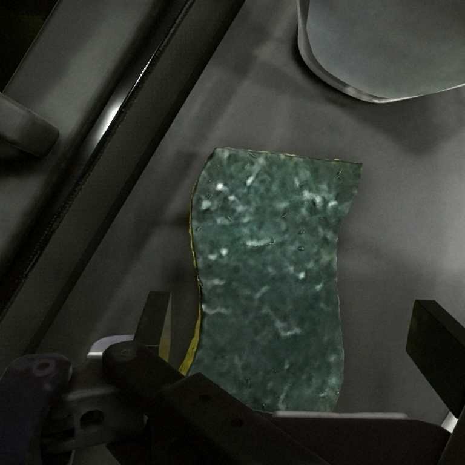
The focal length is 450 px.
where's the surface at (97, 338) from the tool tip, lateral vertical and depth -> left: 0.081 m, then down: 0.030 m, then forward: 0.031 m
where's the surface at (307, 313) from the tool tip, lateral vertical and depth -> right: 0.012 m, then down: 0.010 m, then forward: 0.012 m
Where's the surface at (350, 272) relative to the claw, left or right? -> right
